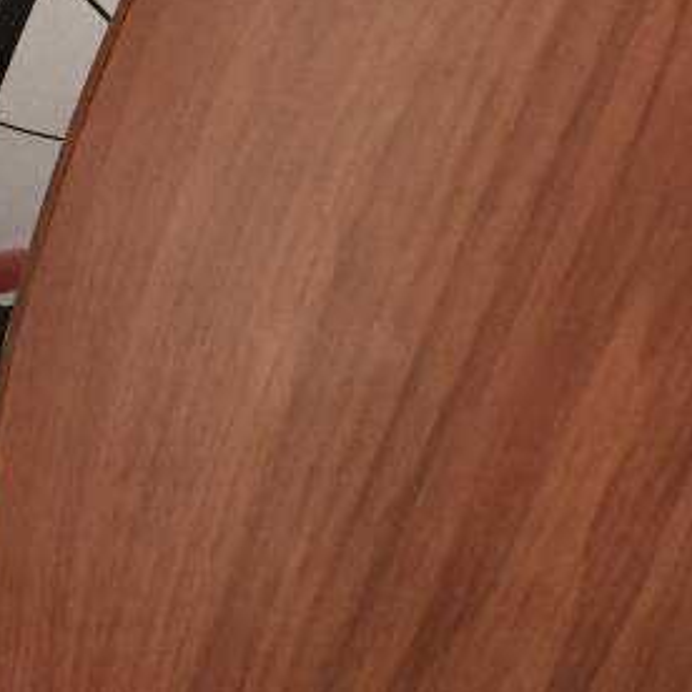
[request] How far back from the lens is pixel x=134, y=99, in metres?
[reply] approximately 0.156 m
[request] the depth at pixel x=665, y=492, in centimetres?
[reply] approximately 14.4 cm
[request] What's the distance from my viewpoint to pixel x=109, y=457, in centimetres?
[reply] approximately 16.3 cm
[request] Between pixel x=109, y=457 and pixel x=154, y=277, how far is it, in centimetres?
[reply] approximately 4.0 cm
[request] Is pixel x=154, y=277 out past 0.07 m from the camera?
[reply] yep
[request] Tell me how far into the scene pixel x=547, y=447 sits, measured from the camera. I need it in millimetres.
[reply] approximately 147 mm
